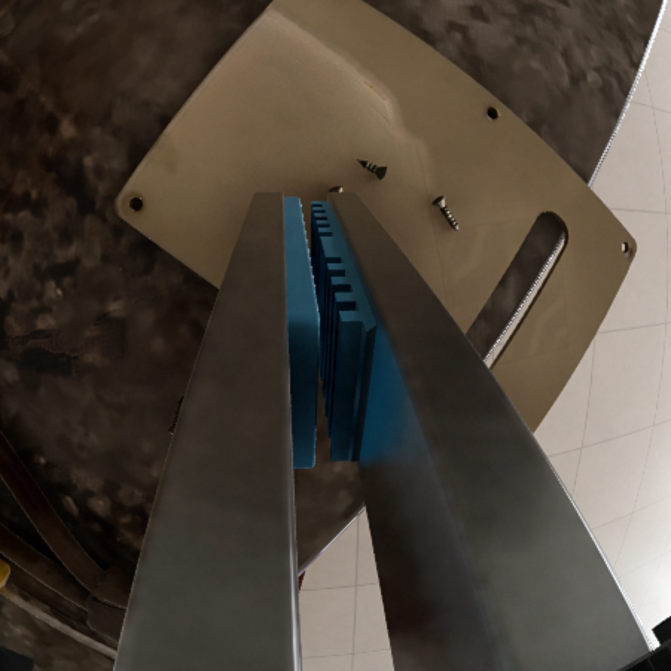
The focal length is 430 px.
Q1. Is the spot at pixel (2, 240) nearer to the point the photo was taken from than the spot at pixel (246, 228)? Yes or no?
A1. no

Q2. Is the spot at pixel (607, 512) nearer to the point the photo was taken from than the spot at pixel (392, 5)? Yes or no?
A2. no

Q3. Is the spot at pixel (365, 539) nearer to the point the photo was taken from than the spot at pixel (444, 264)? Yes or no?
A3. no

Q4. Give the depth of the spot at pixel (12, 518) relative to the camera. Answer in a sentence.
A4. The spot at pixel (12, 518) is at a depth of 11.0 centimeters.

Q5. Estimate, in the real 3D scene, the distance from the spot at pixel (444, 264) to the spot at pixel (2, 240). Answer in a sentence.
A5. In the real scene, the spot at pixel (444, 264) and the spot at pixel (2, 240) are separated by 12.7 centimeters, point to point.

